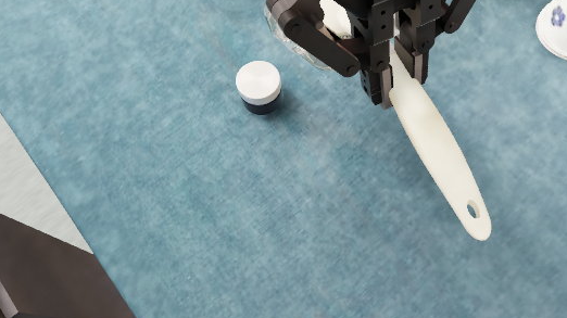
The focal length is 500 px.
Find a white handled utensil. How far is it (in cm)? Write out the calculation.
Location: (415, 113)
Opposite edges: (417, 152), (451, 133)
Size in the image = √((451 - 417)² + (152 - 133)²) = 39 px
True size ≈ 2.4 cm
Distance from the camera = focal length × true size / size in the image = 500 × 2.4 / 39 = 30.8 cm
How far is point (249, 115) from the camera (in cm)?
47.9
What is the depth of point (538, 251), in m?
0.424
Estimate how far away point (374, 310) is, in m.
0.407
